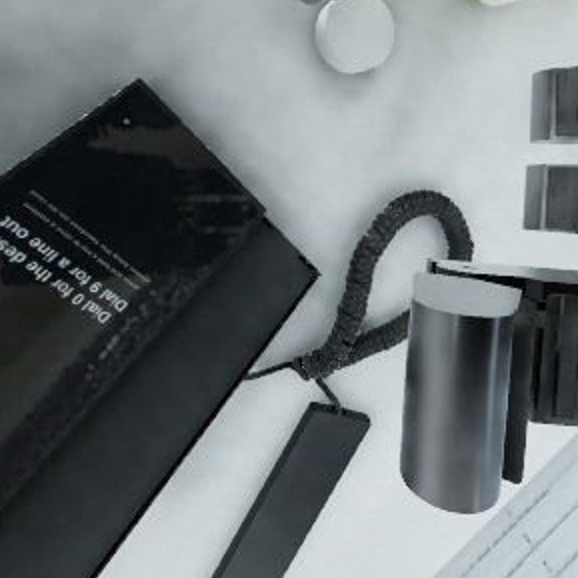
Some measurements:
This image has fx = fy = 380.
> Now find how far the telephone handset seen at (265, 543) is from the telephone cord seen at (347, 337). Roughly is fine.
about 6 in
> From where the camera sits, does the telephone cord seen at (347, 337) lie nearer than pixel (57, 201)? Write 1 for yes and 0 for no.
0
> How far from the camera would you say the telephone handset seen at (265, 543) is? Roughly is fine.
about 12 in
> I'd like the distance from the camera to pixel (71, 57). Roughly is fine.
about 6 in
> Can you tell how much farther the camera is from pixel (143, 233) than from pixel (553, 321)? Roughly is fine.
about 4 in
